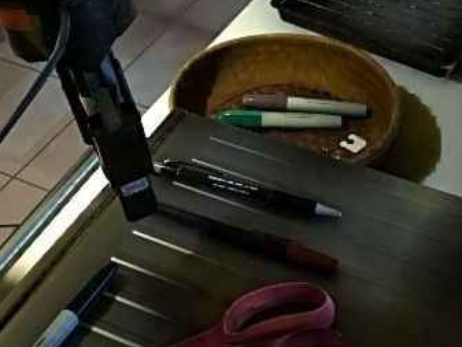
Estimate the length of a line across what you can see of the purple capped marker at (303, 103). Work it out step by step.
True size: about 13.9 cm
Endpoints: (242, 100), (367, 107)
Apparent size = sqrt((367 - 242)^2 + (107 - 100)^2) = 125 px
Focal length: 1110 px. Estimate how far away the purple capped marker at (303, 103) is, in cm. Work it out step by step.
Distance = focal length * true size / apparent size = 1110 * 13.9 / 125 = 123.4 cm
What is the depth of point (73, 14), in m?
0.588
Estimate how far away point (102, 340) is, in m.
0.679
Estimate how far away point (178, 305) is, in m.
0.701
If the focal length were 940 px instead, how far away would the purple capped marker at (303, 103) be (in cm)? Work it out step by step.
Distance = focal length * true size / apparent size = 940 * 13.9 / 125 = 104.5 cm
